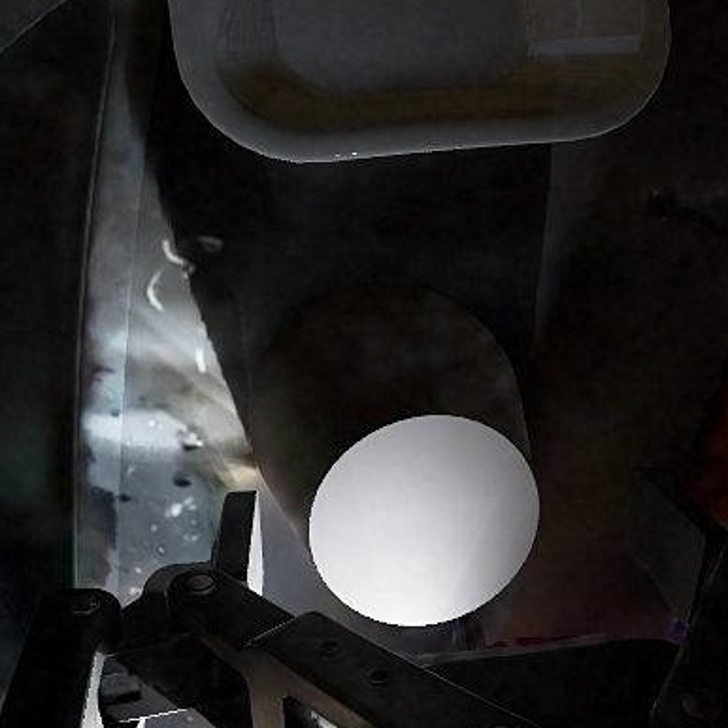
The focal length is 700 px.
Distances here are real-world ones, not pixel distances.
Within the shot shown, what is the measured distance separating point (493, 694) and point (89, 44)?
0.267 m

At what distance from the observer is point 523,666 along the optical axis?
90 mm

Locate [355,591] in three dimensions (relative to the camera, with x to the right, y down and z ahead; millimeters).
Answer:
(-2, 55, 165)

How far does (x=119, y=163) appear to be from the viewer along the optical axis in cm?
20.8

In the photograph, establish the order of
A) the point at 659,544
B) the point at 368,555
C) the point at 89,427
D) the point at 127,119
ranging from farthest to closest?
1. the point at 89,427
2. the point at 127,119
3. the point at 368,555
4. the point at 659,544

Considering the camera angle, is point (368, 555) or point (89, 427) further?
point (89, 427)

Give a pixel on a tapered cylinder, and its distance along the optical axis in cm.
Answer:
[361, 481], 15.9 cm

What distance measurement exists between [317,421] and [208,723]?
0.084m

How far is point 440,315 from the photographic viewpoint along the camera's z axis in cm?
20.9

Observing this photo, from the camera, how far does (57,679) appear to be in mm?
81

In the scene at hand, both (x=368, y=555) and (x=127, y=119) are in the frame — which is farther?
(x=127, y=119)

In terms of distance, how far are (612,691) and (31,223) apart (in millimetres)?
317

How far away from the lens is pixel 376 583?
16.5 centimetres

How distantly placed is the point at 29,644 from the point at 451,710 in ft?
0.197

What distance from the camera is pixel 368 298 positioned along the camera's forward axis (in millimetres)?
212

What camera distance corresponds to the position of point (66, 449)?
12.98 inches

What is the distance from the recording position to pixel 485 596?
17.0cm

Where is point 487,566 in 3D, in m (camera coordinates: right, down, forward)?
(0.031, 0.050, 0.168)
